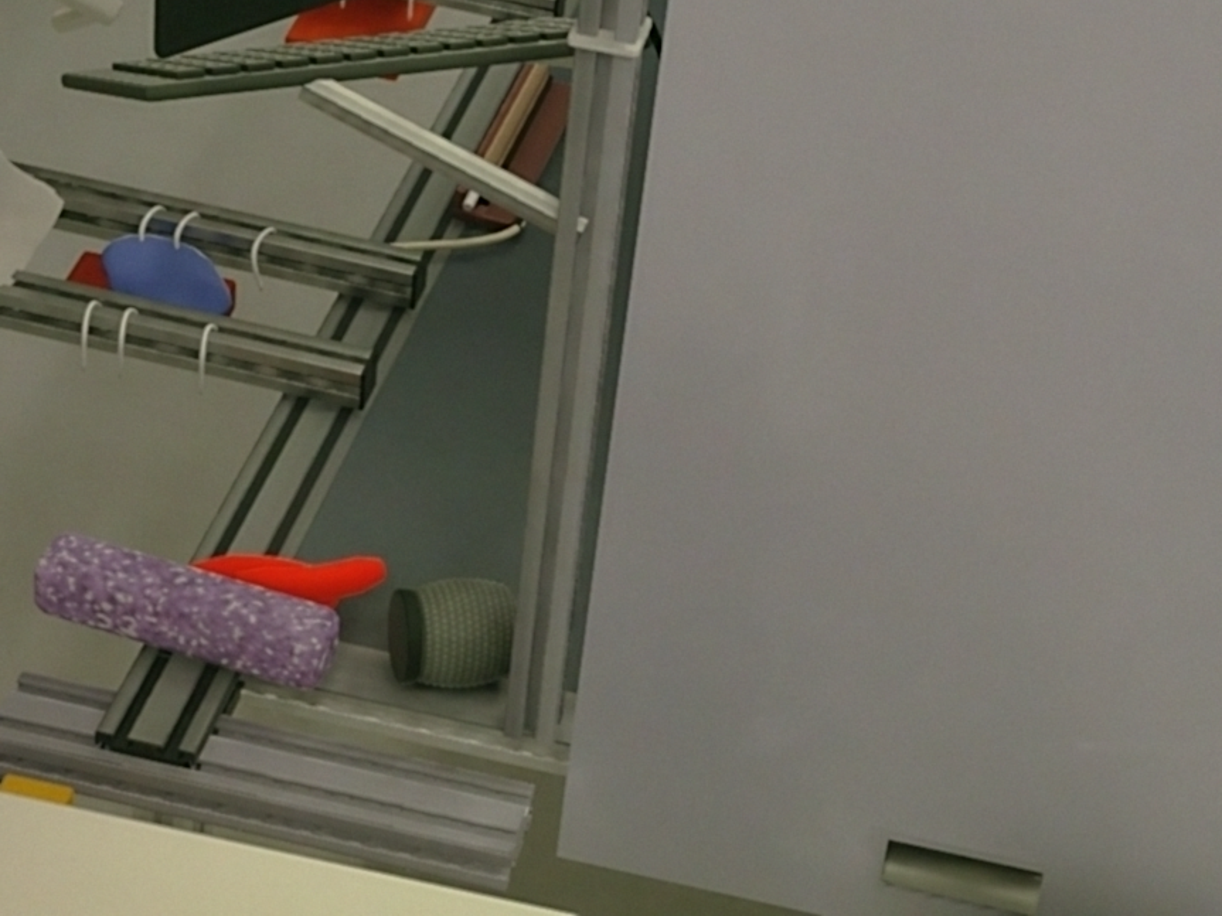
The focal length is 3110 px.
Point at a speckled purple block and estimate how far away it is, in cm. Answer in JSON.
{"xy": [71, 567], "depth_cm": 182.2}
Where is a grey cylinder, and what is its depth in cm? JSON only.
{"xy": [450, 616], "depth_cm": 179.6}
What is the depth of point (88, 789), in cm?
178.0
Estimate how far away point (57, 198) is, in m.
2.15
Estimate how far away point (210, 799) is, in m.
1.76
